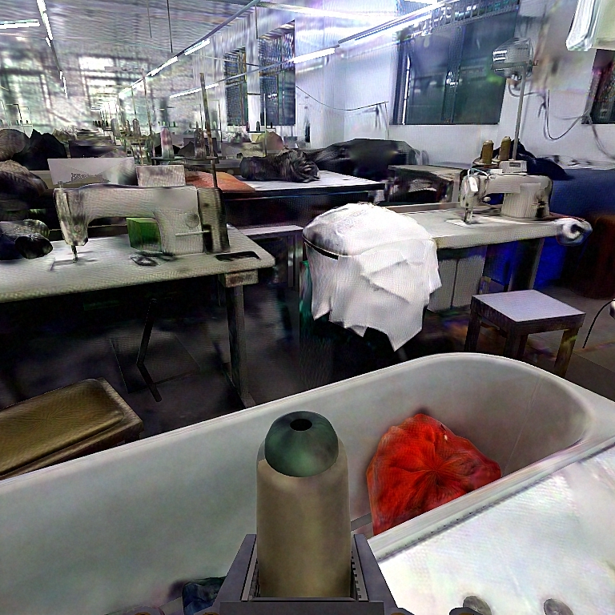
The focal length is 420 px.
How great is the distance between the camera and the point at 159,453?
2.102 feet

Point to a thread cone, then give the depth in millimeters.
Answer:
(293,475), 139 millimeters

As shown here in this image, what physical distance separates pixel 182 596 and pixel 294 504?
668 millimetres

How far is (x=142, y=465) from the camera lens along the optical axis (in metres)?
0.632

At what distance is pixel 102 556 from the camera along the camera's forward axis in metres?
0.617

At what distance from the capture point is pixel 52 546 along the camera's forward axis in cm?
58.9

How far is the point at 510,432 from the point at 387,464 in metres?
0.261

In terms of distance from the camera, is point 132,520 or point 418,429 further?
point 418,429

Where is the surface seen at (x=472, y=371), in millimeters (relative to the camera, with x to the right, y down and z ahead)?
(333, 129, 849)

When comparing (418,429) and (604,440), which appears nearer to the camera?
(604,440)

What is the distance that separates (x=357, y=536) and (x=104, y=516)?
1.891ft

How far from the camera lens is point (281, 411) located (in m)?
0.719

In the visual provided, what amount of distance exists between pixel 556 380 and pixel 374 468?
14.23 inches

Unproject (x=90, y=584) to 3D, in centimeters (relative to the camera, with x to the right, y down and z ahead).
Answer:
(-31.7, 40.4, 61.2)

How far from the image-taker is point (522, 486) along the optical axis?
0.520 meters

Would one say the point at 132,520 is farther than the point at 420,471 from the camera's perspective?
No

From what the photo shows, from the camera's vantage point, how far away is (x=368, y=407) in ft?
2.587

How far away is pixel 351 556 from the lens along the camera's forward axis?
0.168 metres
